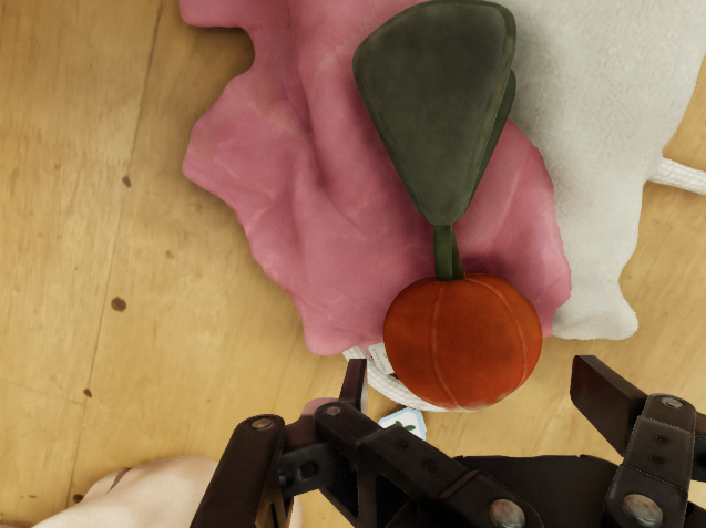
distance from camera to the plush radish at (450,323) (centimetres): 17
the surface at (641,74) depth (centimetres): 15
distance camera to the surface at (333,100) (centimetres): 18
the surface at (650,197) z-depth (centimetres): 21
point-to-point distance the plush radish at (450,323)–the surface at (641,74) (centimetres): 13
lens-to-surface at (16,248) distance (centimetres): 26
